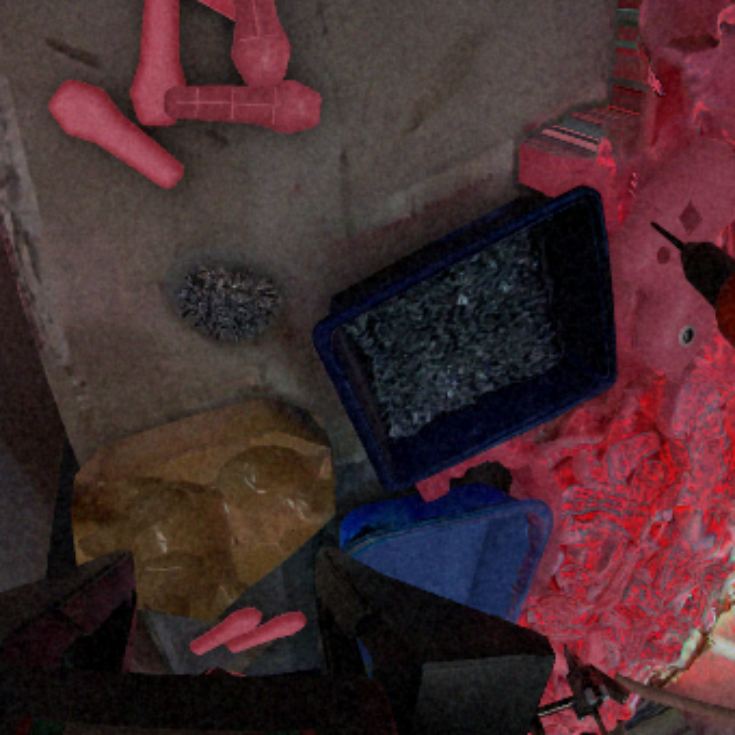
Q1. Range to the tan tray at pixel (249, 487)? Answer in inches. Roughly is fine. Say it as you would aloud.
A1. Sixteen inches.

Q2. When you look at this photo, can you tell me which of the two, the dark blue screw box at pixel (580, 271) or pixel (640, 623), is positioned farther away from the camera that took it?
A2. Pixel (640, 623).

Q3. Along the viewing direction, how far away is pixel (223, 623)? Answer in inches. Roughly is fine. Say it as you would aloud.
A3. Nineteen inches.

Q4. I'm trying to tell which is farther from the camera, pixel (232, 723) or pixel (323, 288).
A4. Pixel (323, 288).

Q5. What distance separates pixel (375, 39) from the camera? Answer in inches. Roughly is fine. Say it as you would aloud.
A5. Eleven inches.

